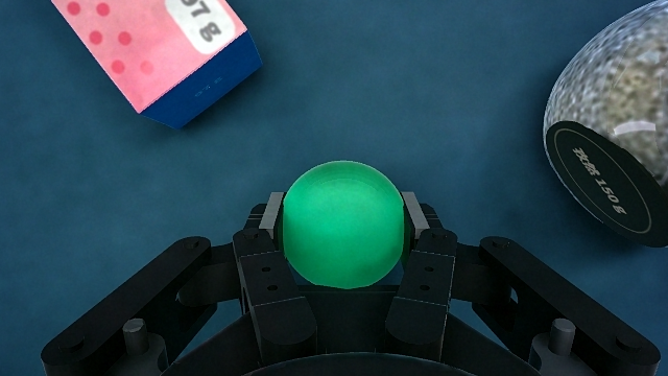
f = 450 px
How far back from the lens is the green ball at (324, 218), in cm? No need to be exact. 16 cm.
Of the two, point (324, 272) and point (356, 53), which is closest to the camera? Point (324, 272).
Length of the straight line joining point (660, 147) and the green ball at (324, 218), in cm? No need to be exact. 11 cm.
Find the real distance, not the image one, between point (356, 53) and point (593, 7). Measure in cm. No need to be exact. 12 cm.
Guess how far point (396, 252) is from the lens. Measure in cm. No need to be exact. 17 cm.
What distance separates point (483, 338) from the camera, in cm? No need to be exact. 10 cm.
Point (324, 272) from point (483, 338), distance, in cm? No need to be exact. 7 cm.
